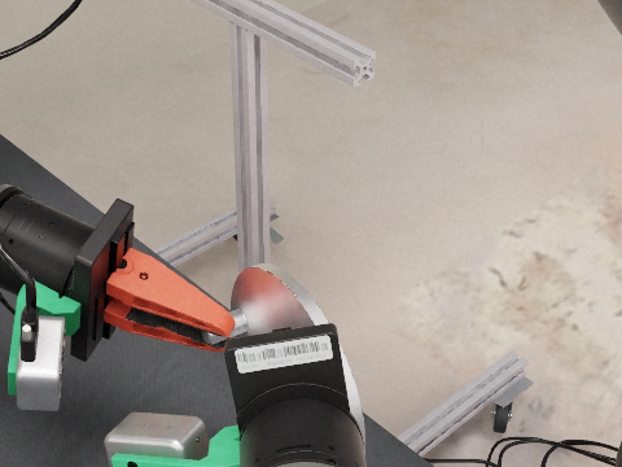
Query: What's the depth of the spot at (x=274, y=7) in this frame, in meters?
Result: 1.5 m
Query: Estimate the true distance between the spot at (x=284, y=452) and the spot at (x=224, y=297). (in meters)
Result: 1.9 m
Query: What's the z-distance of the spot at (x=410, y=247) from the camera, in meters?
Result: 2.5 m
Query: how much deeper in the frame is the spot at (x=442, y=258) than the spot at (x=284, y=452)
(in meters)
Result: 2.0 m
